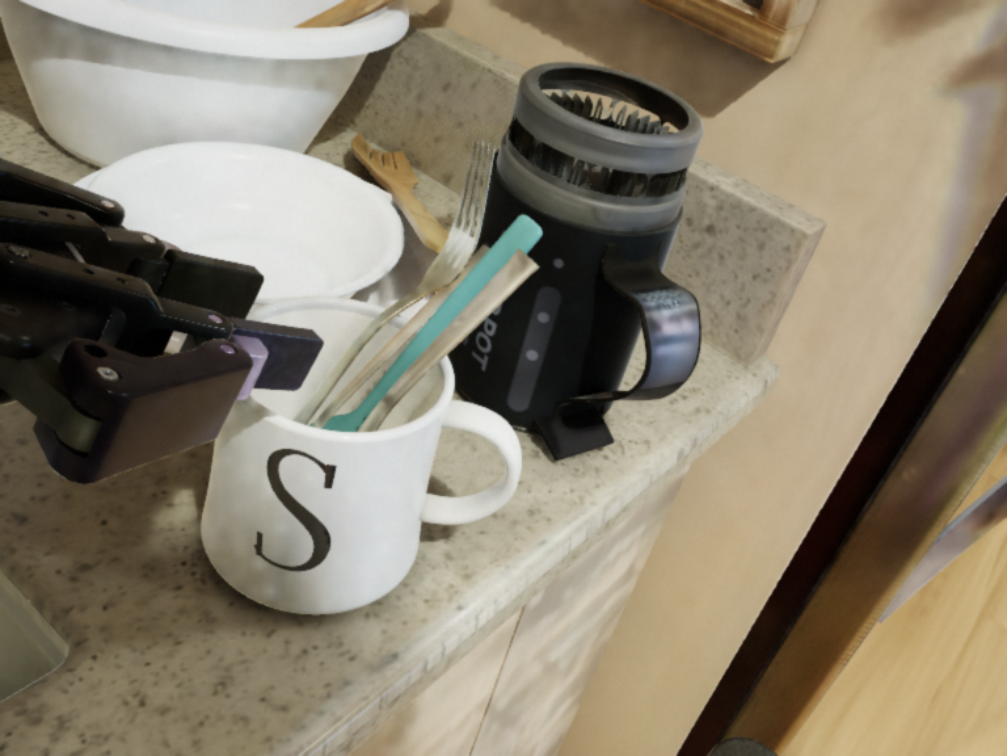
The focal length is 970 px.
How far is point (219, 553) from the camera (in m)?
0.408
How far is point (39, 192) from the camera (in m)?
0.303
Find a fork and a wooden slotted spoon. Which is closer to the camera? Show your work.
Fork: at (450, 336), depth ≈ 38.9 cm
Wooden slotted spoon: at (404, 177), depth ≈ 73.8 cm
Compare the depths: 38.9 < 73.8
Closer: fork
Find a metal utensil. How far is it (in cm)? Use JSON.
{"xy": [442, 276], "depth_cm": 42.0}
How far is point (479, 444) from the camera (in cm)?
52.5
